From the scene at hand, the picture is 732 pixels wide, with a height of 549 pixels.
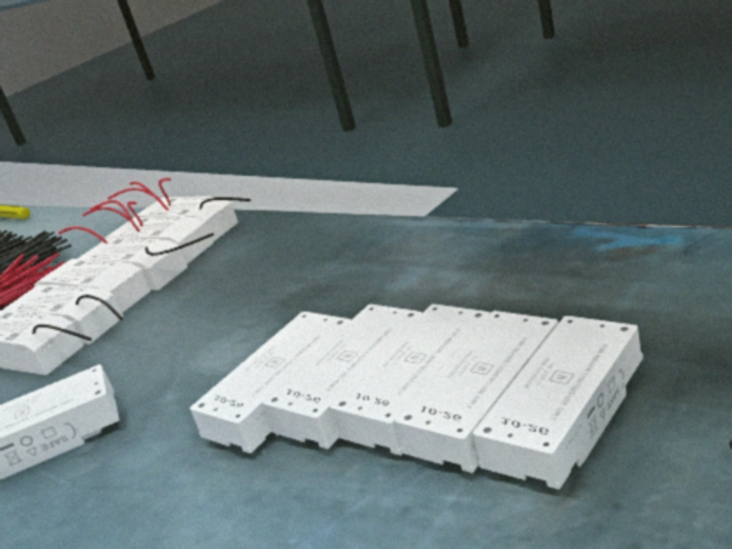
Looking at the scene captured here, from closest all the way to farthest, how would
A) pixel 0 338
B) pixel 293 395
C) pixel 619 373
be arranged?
1. pixel 619 373
2. pixel 293 395
3. pixel 0 338

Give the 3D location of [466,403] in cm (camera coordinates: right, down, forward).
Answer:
(4.5, 5.8, 37.6)

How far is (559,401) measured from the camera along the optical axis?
1.184 ft

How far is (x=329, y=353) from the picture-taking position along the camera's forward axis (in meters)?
0.44

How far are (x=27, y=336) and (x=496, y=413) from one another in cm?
34.3

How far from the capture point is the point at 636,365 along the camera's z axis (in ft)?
1.30

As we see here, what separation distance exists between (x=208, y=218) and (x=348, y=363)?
0.961 ft

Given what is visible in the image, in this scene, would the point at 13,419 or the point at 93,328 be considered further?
the point at 93,328

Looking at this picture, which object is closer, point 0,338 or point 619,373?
point 619,373

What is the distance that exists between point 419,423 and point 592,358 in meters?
0.09

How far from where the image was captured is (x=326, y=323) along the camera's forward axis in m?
0.47

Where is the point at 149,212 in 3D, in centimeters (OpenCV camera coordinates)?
(-18.6, -5.3, 71.8)

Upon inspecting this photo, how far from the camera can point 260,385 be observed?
1.422 ft

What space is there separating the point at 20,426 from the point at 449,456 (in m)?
0.24

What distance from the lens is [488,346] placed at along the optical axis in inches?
16.21

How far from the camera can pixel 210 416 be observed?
421 mm

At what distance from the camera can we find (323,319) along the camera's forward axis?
1.565 ft
